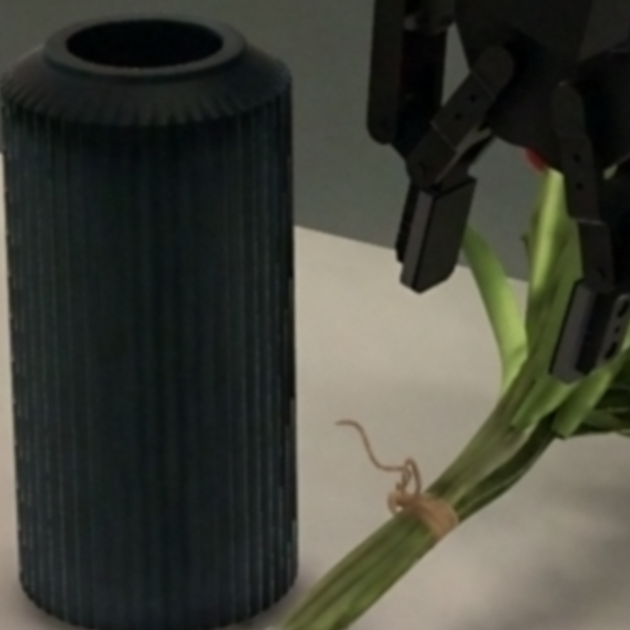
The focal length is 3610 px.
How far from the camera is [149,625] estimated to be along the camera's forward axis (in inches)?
47.55

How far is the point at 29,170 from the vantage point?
116.4cm

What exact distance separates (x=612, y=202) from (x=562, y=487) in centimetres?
24.1

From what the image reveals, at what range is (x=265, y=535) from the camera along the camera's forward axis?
121.5 centimetres

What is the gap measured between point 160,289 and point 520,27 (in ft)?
0.654

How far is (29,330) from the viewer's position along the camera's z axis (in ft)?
3.904

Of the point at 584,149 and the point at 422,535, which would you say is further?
the point at 422,535

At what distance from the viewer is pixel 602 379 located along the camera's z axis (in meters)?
1.211

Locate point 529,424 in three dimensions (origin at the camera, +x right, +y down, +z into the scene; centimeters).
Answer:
(7.1, 3.6, 120.0)

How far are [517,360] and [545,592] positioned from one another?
84mm

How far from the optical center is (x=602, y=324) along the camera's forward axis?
1.119 m

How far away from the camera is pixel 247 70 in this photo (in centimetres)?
116.7

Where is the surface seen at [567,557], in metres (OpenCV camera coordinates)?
(0.088, 0.085, 1.266)

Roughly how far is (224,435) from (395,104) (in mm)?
130

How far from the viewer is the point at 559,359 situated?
3.705 feet

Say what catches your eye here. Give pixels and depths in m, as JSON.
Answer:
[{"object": "dark ribbed vase", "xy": [169, 365], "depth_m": 1.172}]
